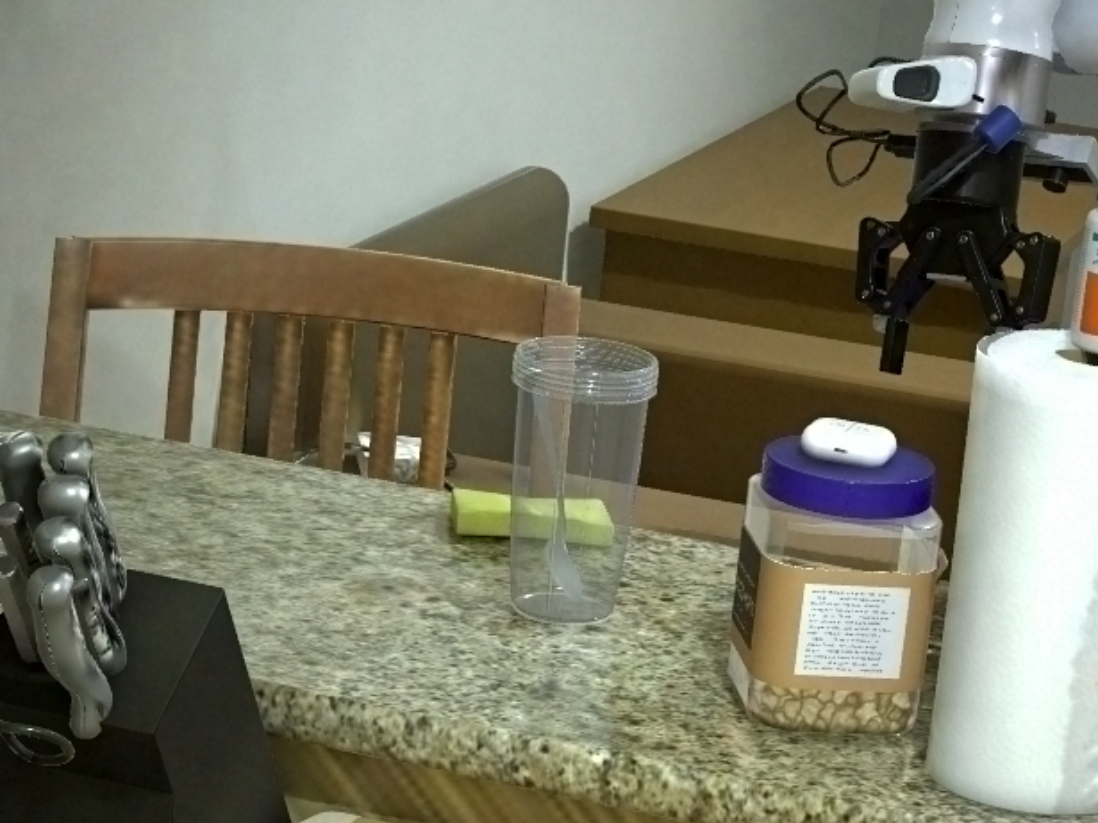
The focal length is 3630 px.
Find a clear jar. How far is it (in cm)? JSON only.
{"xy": [806, 666], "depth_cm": 235.1}
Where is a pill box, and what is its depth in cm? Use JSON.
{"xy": [822, 443], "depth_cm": 235.7}
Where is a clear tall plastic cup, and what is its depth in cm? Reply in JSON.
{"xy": [565, 522], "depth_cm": 250.0}
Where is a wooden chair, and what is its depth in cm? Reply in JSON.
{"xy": [243, 284], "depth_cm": 321.7}
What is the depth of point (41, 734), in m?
2.10
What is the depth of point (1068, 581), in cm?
222.7
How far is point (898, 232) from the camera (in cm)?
248.4
